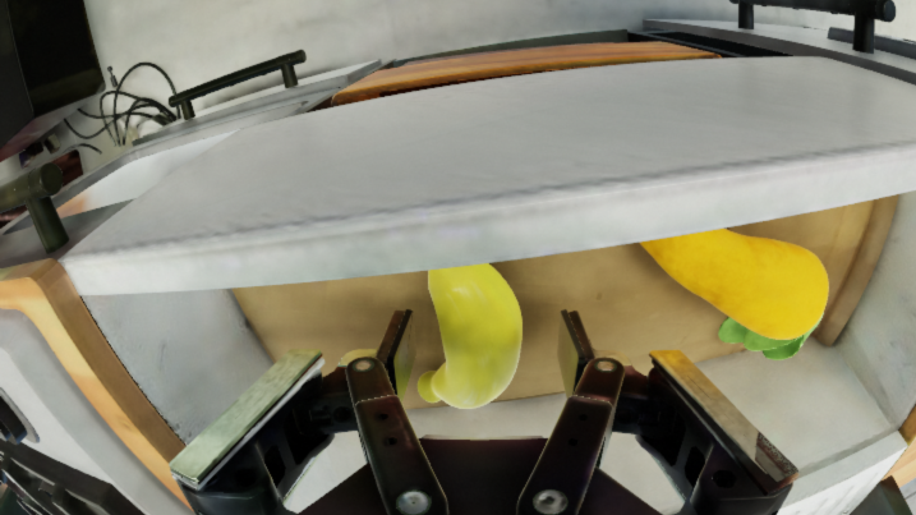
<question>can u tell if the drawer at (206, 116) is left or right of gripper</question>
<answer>left</answer>
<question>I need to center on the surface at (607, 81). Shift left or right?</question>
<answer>right</answer>
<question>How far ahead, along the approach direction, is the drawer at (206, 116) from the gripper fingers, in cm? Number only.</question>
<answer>28.9</answer>
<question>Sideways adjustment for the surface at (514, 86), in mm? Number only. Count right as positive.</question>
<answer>12</answer>
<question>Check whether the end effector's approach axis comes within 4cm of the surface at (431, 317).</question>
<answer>Yep.</answer>
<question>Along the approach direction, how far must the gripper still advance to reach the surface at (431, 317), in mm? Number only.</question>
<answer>14</answer>
